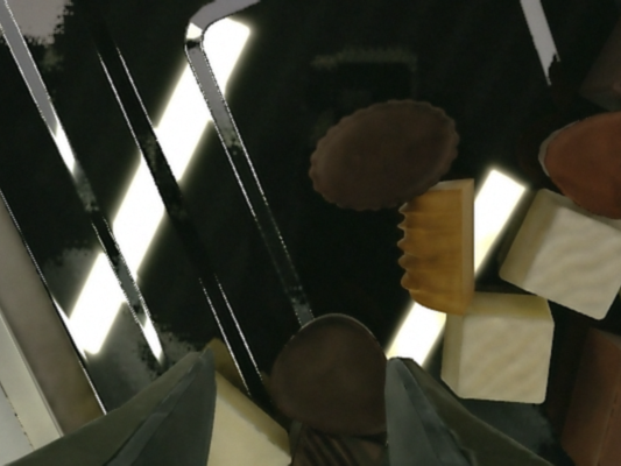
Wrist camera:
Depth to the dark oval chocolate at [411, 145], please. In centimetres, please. 16.4
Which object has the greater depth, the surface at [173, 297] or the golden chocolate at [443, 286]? surface at [173, 297]
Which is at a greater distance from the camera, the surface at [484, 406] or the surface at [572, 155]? surface at [484, 406]
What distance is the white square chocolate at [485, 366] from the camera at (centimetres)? 17.5
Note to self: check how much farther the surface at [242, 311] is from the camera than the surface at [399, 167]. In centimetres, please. 2.9
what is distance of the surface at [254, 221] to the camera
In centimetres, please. 18.9
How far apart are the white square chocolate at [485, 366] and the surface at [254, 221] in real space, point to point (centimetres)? 7.3
